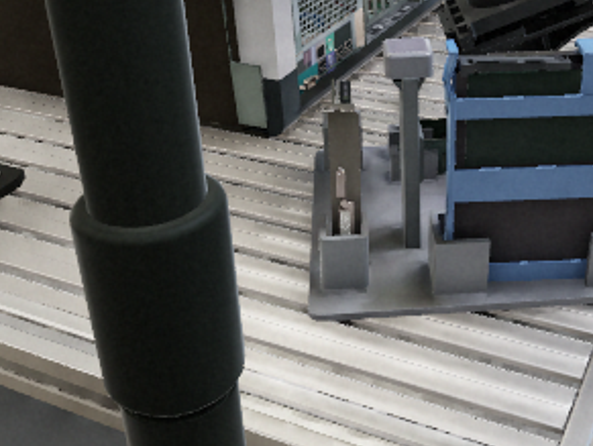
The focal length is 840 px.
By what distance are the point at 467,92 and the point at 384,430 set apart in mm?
182

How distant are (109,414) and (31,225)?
0.637 ft

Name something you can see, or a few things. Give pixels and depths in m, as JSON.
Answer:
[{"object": "grey parts holder", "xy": [394, 269], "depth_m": 0.543}, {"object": "graphics card", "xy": [345, 180], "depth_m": 0.506}, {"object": "hard drive", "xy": [553, 113], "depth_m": 0.447}]

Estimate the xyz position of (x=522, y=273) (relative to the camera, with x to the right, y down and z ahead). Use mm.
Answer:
(139, 32, 513)

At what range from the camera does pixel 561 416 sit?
43.2cm

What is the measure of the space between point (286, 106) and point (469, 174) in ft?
0.90

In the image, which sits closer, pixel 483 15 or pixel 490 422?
pixel 490 422

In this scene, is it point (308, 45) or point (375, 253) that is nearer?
point (375, 253)

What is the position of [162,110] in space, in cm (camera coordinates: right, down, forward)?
(-3.5, -2.9, 22.2)

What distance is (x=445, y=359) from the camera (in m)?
0.48

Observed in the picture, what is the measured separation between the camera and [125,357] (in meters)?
0.26

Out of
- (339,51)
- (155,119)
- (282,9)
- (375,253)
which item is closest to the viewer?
(155,119)

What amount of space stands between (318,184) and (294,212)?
1.32 inches

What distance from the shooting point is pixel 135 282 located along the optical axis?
240mm

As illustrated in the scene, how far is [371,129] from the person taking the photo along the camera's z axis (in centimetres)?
73.5

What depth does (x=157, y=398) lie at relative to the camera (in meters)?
0.26

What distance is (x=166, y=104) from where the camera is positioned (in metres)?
0.22

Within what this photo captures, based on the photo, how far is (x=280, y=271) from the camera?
0.56m
